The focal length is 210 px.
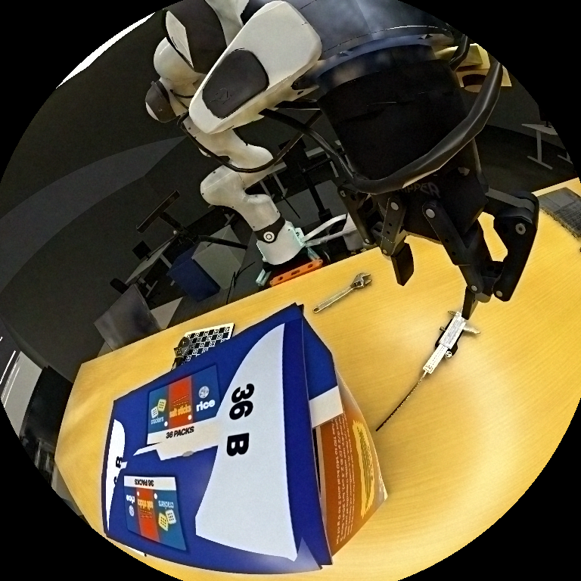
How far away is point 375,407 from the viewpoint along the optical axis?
0.871 feet

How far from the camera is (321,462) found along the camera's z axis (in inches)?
2.79

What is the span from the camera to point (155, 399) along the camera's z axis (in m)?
0.14

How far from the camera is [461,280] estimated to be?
32.4cm

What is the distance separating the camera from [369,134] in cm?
6.6

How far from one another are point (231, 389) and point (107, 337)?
1252 mm

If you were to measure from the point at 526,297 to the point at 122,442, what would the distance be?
612 millimetres

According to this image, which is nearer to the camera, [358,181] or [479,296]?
[358,181]

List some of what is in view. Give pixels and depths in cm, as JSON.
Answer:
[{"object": "snack box", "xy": [257, 406], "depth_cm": 10.3}, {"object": "silver caliper", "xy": [448, 339], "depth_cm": 26.0}, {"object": "silver adjustable wrench", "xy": [356, 282], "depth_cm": 44.6}]

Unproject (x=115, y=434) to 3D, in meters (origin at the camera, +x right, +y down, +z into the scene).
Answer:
(-0.176, 0.145, 0.127)

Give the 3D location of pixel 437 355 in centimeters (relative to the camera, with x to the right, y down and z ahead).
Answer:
(21.9, 9.6, 25.5)

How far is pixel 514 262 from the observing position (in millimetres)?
61

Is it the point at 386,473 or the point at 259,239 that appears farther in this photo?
the point at 259,239

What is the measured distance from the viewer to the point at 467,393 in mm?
204

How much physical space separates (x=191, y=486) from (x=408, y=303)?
0.41 meters

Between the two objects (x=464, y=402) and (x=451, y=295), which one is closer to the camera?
(x=464, y=402)

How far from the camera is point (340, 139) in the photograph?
0.08 metres

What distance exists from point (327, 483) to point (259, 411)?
2.03 inches
